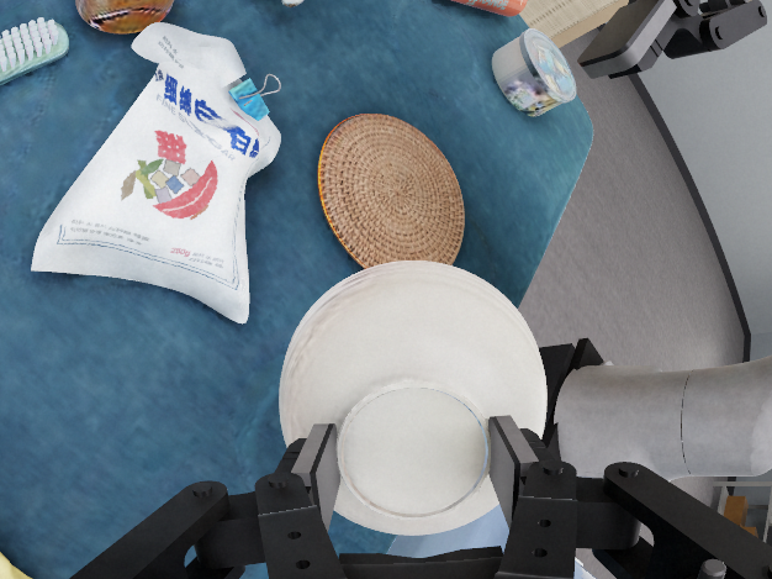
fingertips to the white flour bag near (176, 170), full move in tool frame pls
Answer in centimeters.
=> 12.8 centimeters to the left, 11.0 centimeters up and 10.3 centimeters forward
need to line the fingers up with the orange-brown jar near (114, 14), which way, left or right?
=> left
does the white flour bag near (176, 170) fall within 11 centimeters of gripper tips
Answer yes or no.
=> no
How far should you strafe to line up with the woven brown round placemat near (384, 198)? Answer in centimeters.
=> 1.8 centimeters to the left
